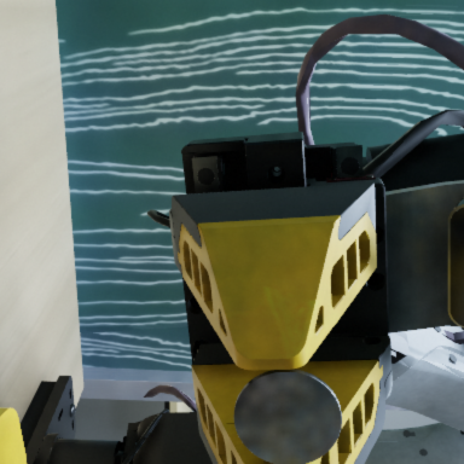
| the coin depth along approach from the gripper tips | 4.1 centimeters |
| lateral correction for point (212, 438) | left 0.8 centimeters |
| end effector to point (367, 365) axial | 8.7 centimeters |
| forward reach from the gripper tips to point (447, 398) | 22.7 centimeters |
